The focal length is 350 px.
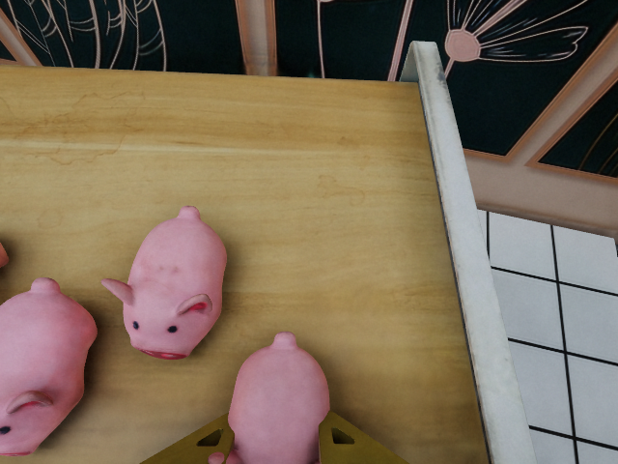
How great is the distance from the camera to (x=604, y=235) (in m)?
0.56

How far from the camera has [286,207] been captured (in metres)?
0.15

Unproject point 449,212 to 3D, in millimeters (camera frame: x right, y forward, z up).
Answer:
(51, 127, 7)

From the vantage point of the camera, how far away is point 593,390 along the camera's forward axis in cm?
43.8

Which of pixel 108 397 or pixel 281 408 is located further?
pixel 108 397

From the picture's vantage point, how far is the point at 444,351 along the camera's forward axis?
0.13 metres

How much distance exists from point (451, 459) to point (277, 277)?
3.32 inches

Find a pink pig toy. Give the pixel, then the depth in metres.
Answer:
[180,306], 0.104 metres

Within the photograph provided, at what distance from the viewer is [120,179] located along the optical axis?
155 millimetres

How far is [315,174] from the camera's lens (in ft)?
0.53

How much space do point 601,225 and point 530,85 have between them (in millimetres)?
320

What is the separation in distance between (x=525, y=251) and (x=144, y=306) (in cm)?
56.2

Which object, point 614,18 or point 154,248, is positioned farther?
point 614,18

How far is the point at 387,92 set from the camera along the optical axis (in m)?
0.19

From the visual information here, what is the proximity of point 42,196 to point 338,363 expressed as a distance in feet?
0.47

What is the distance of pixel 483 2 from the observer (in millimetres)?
311

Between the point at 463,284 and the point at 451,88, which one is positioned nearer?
the point at 463,284

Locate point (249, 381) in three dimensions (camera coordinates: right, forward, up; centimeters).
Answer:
(-1.6, 9.6, -4.1)
